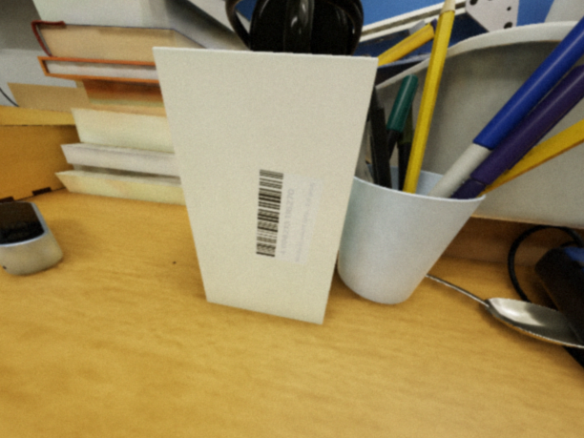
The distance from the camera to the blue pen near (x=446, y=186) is 9.2 cm.
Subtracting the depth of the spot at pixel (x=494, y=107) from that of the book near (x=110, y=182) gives 13.4 cm.
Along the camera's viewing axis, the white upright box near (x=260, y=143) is 6.9 cm out.
